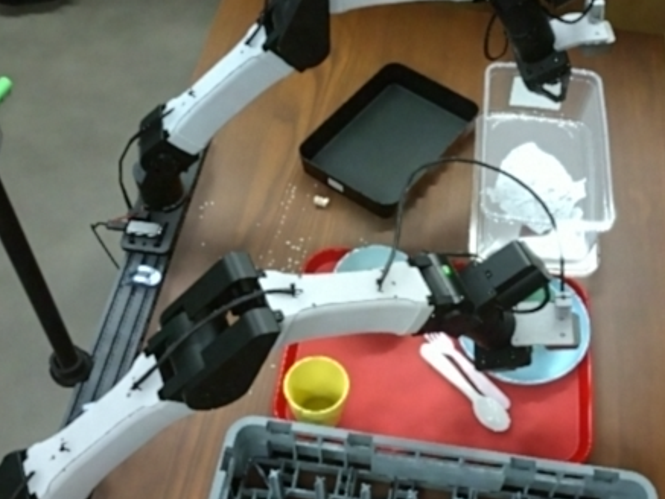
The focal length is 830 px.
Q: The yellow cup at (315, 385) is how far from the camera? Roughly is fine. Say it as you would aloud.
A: one hundred six centimetres
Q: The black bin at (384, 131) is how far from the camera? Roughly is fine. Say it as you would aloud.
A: one hundred thirty-six centimetres
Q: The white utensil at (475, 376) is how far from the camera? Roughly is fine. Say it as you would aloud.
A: one hundred nine centimetres
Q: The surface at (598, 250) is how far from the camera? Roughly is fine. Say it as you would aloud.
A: one hundred twenty-two centimetres
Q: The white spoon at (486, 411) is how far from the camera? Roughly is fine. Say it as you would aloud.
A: one hundred six centimetres
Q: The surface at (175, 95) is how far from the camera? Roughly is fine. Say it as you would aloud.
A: two hundred fifty-two centimetres
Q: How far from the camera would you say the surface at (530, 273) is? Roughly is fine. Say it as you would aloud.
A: eighty-eight centimetres
